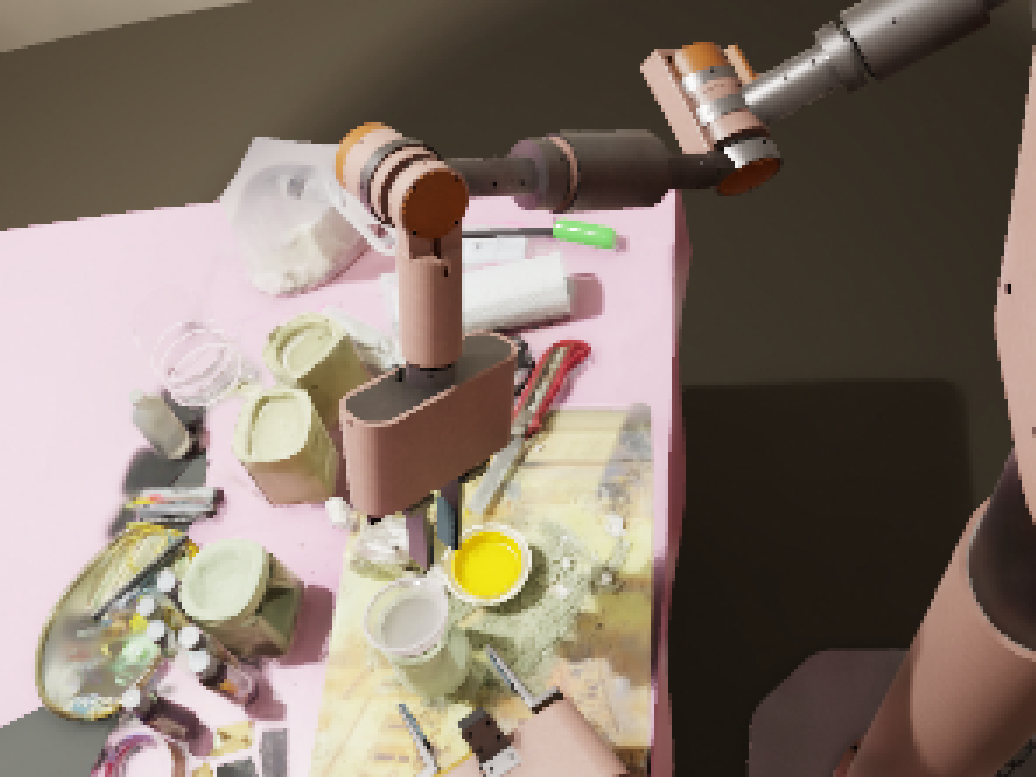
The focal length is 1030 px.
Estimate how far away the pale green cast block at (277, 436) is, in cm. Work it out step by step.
Real size ≈ 12.3 cm
Edges: (257, 395), (311, 503)
Size in pixels = √((311 - 257)² + (503 - 395)²) = 121 px
Depth = focal length · real size / size in pixels = 1030 · 12.3 / 121 = 104.7 cm
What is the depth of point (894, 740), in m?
1.095
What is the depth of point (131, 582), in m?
1.027
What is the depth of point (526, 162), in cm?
69.0
